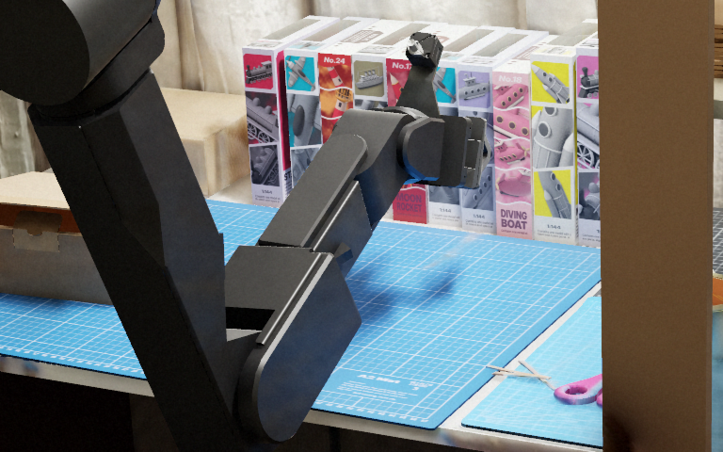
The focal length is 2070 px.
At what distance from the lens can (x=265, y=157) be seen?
225.7cm

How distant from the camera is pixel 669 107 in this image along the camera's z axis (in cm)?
151.2

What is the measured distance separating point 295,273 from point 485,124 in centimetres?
34.1

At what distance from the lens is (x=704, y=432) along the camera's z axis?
62.37 inches

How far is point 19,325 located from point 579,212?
0.573 metres

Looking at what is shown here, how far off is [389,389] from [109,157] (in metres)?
0.413

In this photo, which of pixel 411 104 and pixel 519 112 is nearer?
pixel 411 104

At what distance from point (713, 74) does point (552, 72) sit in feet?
1.851

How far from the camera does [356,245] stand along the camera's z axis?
1780mm

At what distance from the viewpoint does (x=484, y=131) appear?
1.932 meters

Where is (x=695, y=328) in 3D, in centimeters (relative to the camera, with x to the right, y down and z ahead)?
(25.2, 7.7, 156.0)

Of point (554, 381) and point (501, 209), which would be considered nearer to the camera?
point (554, 381)

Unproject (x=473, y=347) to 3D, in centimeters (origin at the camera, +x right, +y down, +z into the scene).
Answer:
(10.1, 11.0, 186.2)

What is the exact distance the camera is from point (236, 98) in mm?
2428

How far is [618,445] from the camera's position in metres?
1.622

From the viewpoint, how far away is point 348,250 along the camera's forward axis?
1.745 meters
